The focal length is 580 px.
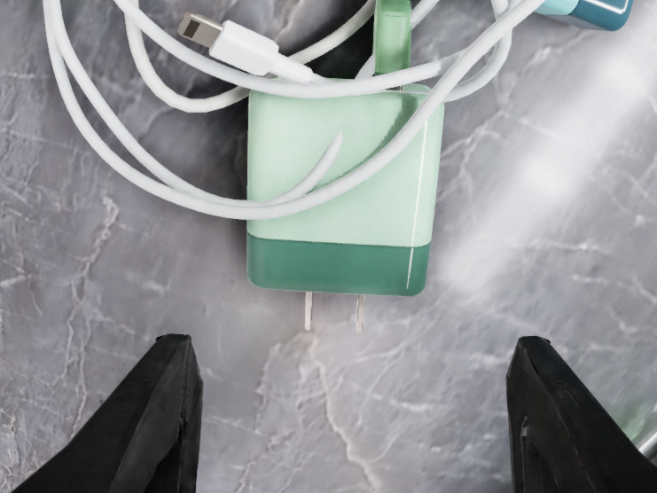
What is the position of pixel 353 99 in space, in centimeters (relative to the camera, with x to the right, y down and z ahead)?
(0.5, -2.9, 11.2)

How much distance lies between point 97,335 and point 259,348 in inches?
1.97

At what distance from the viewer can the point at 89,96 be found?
11.7 cm

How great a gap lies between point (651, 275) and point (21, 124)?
7.29 inches

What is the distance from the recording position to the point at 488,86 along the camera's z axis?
0.14 m

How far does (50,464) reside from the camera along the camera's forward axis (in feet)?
0.22

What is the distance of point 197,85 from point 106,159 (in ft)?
0.10

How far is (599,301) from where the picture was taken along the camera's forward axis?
0.16 metres

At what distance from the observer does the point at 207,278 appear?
158mm

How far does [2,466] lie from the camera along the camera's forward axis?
0.19 metres

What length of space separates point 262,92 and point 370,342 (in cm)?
8.1

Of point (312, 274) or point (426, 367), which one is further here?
point (426, 367)

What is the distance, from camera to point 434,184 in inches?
4.75

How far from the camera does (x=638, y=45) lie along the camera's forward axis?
130 mm

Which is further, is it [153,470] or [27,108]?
[27,108]

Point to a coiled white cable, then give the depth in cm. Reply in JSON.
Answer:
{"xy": [222, 45], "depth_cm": 10.1}

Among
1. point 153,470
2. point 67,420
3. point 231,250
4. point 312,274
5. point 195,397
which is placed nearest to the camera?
point 153,470

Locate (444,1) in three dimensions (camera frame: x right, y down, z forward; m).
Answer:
(0.028, -0.058, 0.128)
